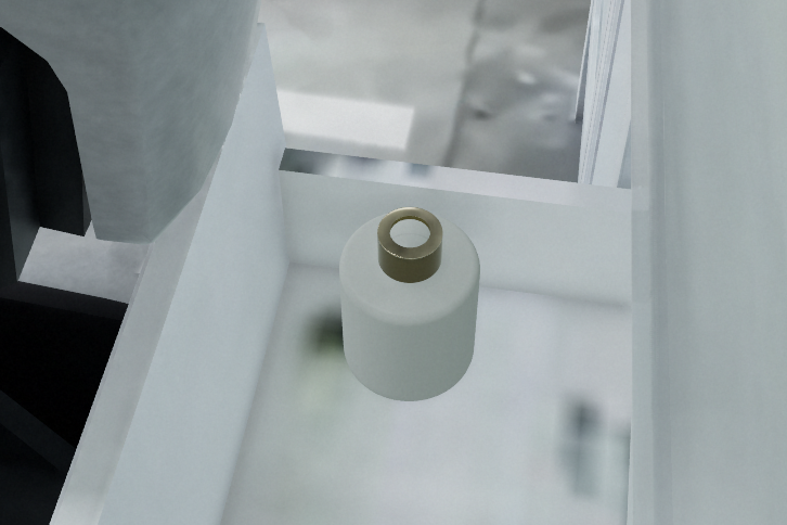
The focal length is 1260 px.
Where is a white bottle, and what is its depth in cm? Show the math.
Position in the image: (413, 349)
Edges: (341, 307), (476, 307)
Apparent size = 476 − 341 = 135 px
True size ≈ 6.3 cm
Distance = focal length × true size / apparent size = 1260 × 6.3 / 135 = 58.8 cm
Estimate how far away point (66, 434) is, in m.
0.944
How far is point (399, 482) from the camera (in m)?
0.594
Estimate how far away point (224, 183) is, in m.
0.542
